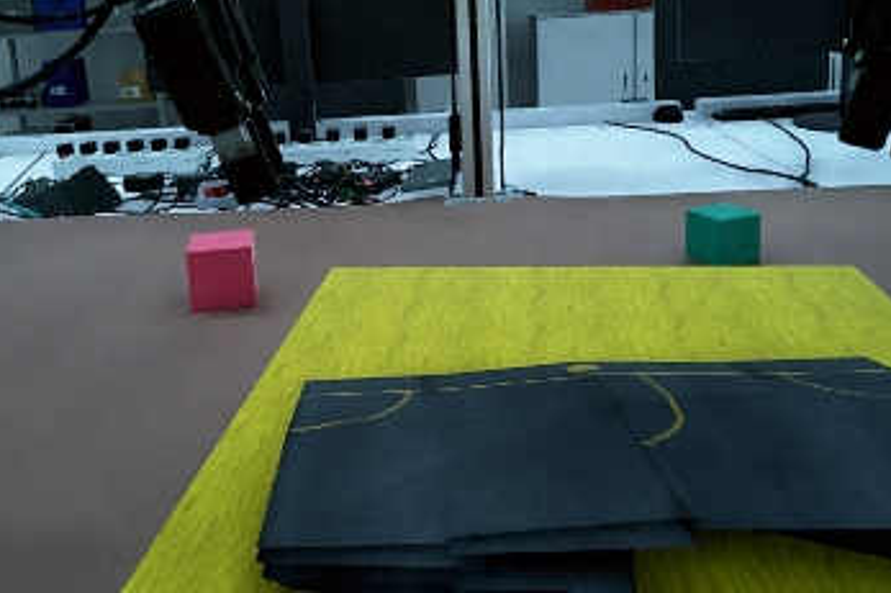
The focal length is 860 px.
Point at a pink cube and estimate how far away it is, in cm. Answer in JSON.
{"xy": [219, 252], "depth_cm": 81.0}
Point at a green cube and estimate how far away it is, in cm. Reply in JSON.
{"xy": [709, 234], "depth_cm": 84.4}
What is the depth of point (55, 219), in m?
1.238
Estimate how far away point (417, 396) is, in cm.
41.4
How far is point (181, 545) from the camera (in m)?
0.332
